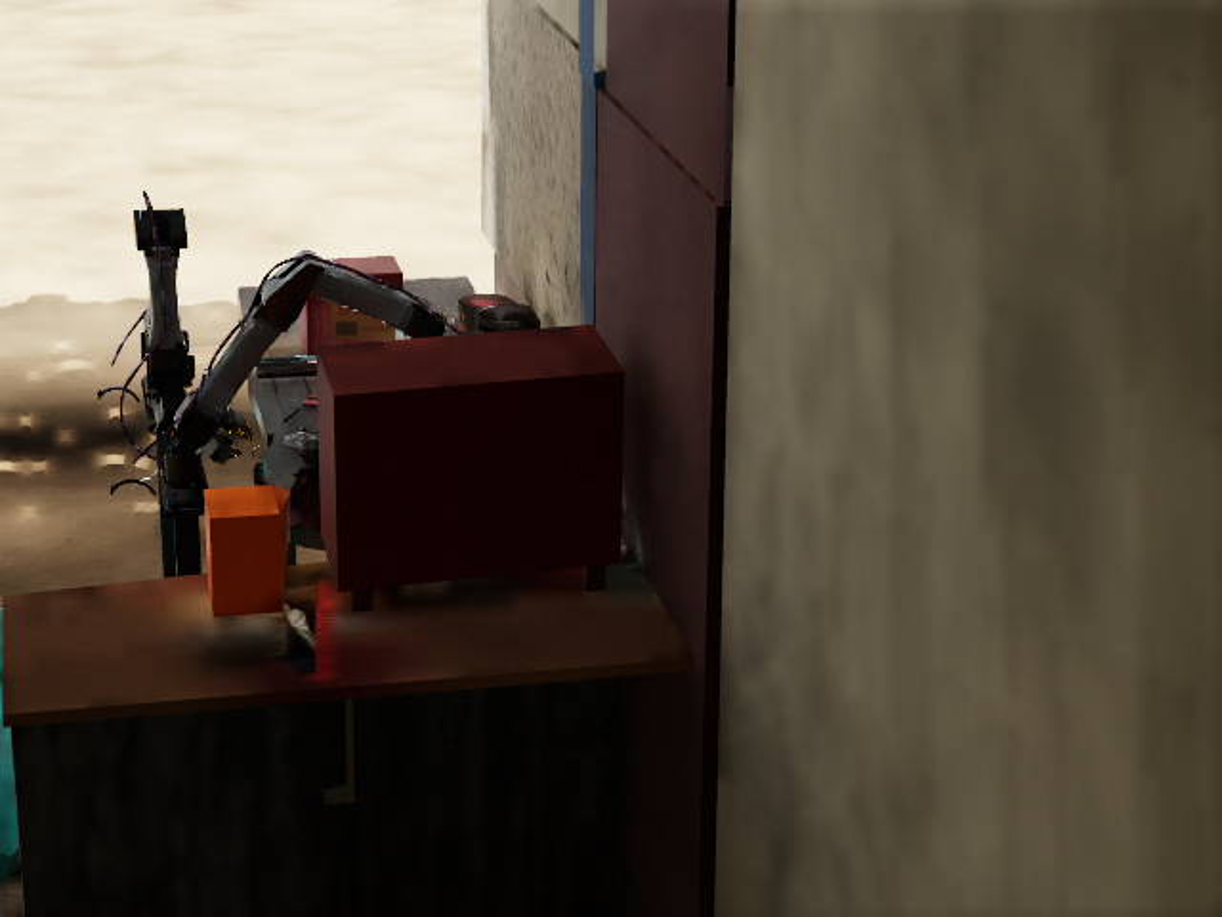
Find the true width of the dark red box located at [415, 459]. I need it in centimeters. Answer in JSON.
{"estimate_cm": 45}

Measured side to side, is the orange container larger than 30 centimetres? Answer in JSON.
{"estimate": false}

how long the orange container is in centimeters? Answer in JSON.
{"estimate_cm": 19}

